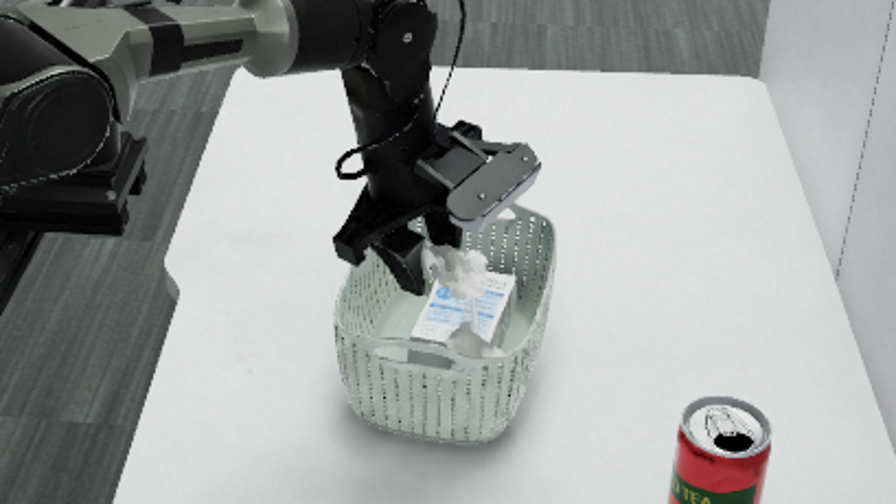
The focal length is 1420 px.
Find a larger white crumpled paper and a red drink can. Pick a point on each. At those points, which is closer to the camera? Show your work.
Larger white crumpled paper: pixel (452, 272), depth: about 103.6 cm
Red drink can: pixel (739, 456), depth: about 85.3 cm
Depths: 85.3 < 103.6
Closer: red drink can
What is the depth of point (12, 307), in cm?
247.1
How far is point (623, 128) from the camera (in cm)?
148.8
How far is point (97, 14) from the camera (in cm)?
78.7
